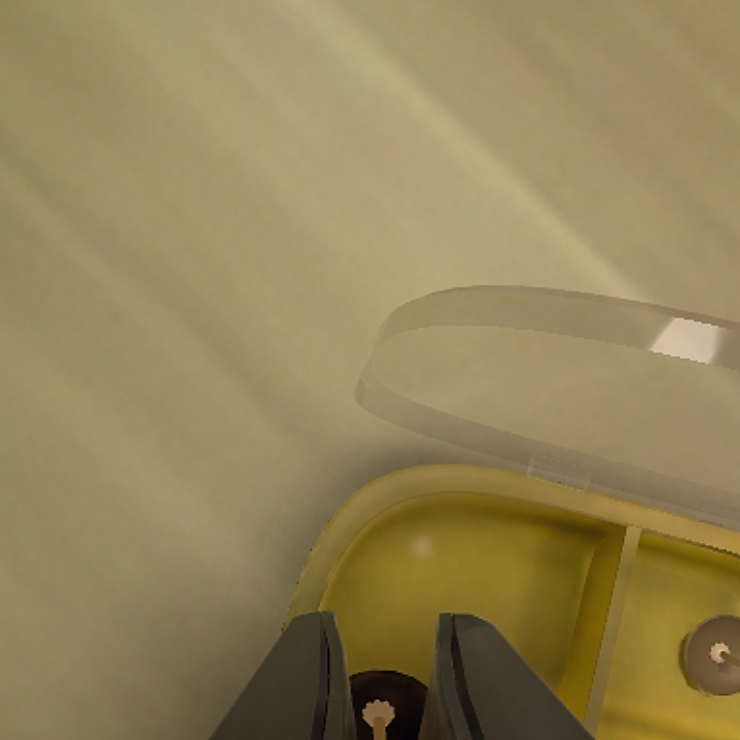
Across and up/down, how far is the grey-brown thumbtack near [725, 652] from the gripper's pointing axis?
right: 45 mm / down: 32 mm
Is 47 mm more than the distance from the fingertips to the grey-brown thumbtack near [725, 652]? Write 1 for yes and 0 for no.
0
